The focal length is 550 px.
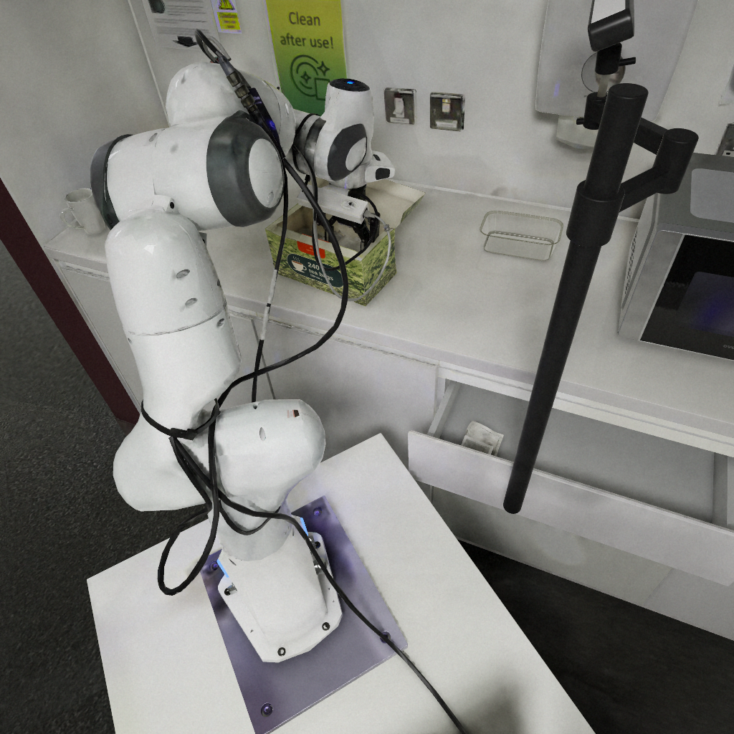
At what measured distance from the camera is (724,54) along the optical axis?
41.35 inches

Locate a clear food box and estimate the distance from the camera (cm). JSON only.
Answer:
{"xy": [507, 234], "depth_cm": 133.3}

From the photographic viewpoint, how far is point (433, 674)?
832 mm

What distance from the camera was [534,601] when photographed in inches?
63.77

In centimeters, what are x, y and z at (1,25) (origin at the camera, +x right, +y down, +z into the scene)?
(-79.9, -74.8, 120.7)

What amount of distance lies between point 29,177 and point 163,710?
4.028ft

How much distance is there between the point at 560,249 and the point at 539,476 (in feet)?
1.916

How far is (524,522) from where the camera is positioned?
1.426m

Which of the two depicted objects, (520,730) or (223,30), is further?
(223,30)

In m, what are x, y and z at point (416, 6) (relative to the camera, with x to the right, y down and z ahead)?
(0.108, -0.789, 1.209)

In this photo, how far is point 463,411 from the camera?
1.222 m

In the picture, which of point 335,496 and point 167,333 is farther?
point 335,496

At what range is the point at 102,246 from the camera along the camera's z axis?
4.624 feet

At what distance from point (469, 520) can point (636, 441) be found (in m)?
0.551

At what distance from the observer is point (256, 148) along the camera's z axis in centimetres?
54.8

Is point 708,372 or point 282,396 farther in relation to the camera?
point 282,396

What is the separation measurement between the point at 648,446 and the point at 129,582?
3.379ft

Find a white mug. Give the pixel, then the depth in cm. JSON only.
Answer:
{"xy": [88, 211], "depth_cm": 139.2}

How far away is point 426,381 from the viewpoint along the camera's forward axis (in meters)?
1.184
